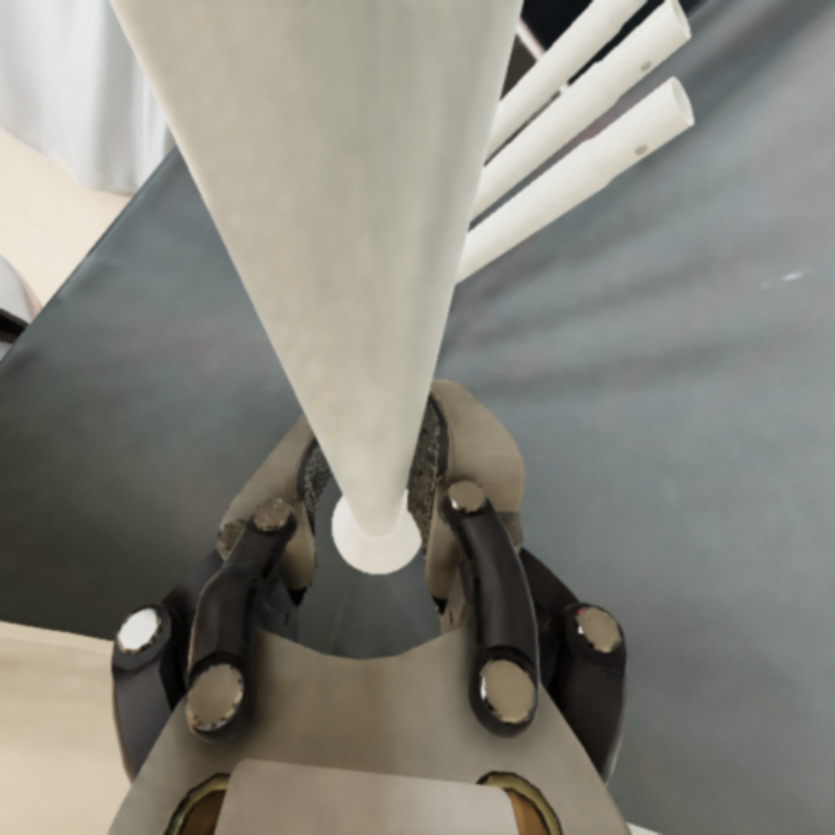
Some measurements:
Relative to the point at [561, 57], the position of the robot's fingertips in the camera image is lower.
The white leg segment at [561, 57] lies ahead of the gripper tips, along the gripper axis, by 297 millimetres.
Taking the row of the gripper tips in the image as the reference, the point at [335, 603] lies below it.
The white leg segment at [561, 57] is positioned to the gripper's right.
